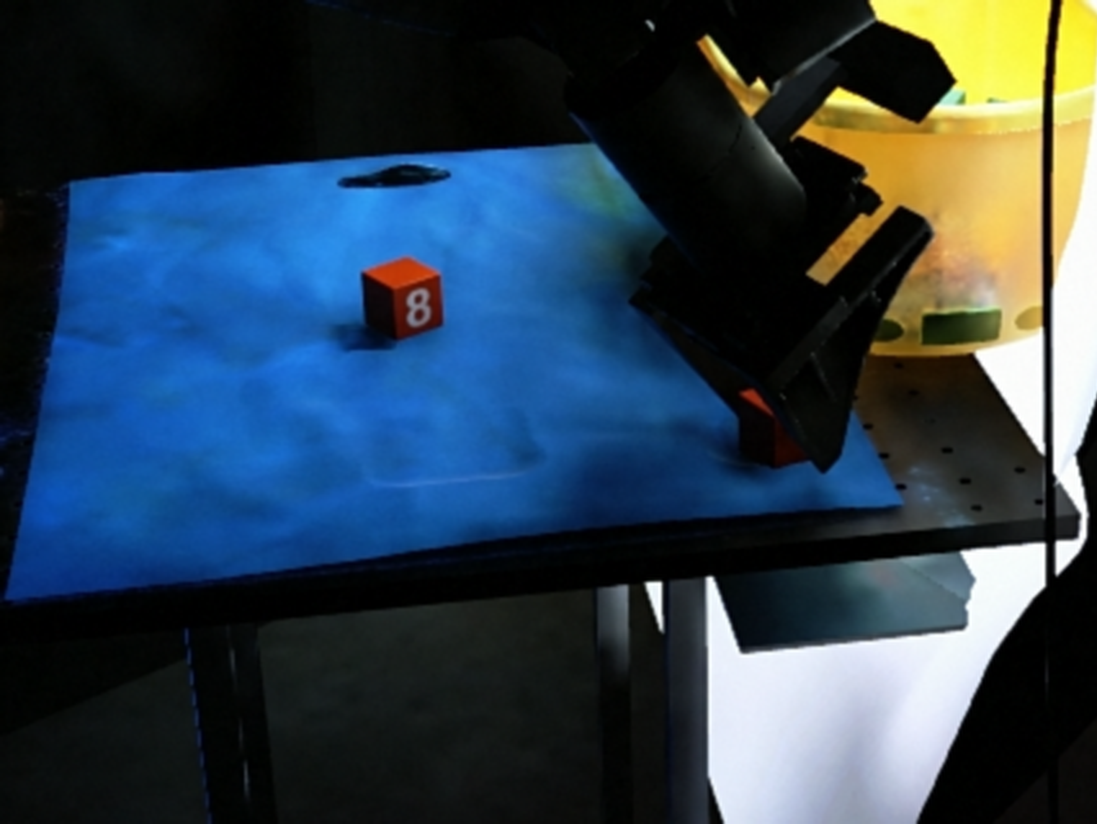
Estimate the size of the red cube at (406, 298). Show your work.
Physical span ≈ 4.1 cm
Endpoints: (363, 302), (442, 296)
Apparent span = √((442 - 363)² + (302 - 296)²) = 79 px
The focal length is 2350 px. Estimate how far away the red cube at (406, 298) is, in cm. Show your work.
Distance = focal length × physical span / apparent span = 2350 × 4.1 / 79 = 122.0 cm
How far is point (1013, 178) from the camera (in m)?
1.104
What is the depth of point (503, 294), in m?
1.243
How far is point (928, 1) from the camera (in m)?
1.342
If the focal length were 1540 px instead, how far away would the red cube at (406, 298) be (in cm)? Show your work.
Distance = focal length × physical span / apparent span = 1540 × 4.1 / 79 = 79.9 cm
